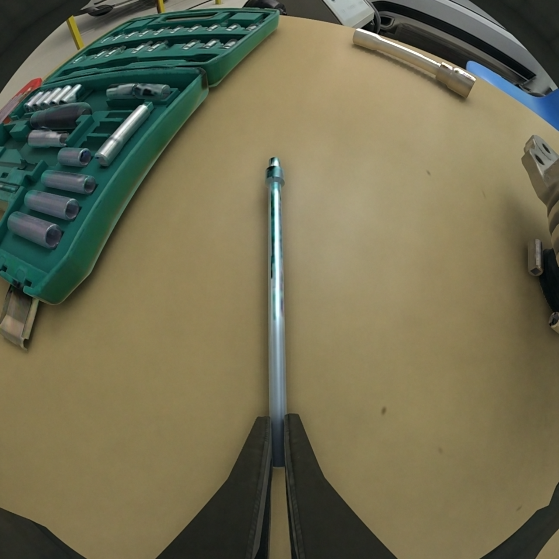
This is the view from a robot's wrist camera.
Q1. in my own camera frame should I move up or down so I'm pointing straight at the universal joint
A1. up

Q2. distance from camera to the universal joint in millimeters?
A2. about 154 mm

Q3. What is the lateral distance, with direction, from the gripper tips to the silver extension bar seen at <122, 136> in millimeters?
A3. 96 mm to the left

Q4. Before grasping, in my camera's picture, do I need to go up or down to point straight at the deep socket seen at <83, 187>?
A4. up

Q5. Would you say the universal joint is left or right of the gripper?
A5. left

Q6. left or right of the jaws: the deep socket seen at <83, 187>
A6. left

